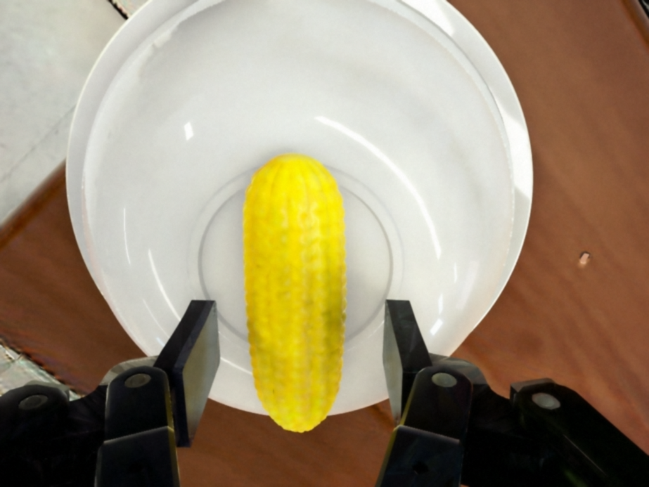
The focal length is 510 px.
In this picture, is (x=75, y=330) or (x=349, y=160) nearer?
(x=349, y=160)

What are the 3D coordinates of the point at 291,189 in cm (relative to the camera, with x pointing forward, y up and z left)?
(13.3, 1.4, 0.9)

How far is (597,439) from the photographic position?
9.0cm

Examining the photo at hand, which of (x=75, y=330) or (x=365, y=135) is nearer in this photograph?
(x=365, y=135)

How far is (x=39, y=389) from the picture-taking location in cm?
10.4

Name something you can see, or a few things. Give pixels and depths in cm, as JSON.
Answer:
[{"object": "yellow corn cob", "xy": [278, 192], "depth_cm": 13.2}]

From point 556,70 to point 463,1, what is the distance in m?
0.05

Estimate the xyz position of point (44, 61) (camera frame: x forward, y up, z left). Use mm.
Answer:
(931, 330, 507)

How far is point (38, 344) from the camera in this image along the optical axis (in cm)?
25.7

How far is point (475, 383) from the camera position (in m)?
0.12

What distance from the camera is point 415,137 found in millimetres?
159

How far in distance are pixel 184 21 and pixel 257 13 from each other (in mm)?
31

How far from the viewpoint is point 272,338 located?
143mm

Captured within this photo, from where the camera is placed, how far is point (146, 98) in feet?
0.54

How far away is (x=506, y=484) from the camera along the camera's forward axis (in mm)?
103

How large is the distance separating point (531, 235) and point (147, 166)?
0.569 ft

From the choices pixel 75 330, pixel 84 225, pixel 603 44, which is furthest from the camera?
pixel 75 330

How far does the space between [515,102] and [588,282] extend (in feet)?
0.32
